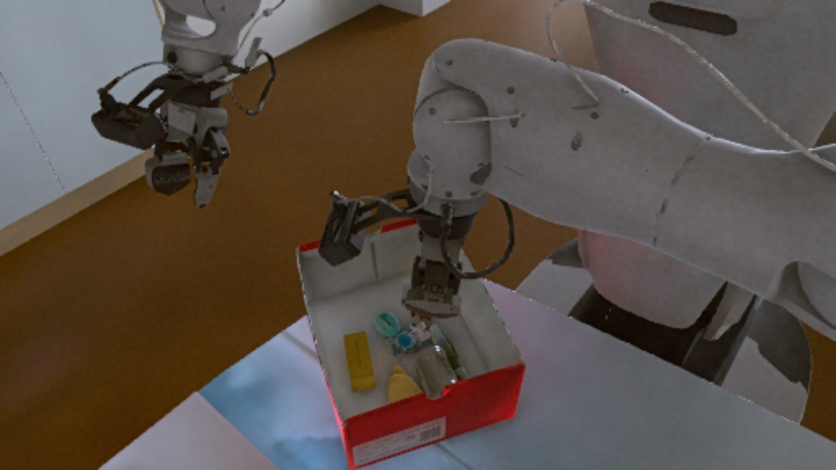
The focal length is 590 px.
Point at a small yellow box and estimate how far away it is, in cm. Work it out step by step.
Location: (360, 361)
Opposite edges: (354, 332), (364, 389)
Size in the image = sqrt((364 - 354)^2 + (389 - 332)^2) = 58 px
Physical size: about 7.3 cm
Distance = focal length * physical size / size in the image = 590 * 7.3 / 58 = 74.3 cm
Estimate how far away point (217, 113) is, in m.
0.68
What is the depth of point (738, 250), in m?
0.34
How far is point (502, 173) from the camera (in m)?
0.45
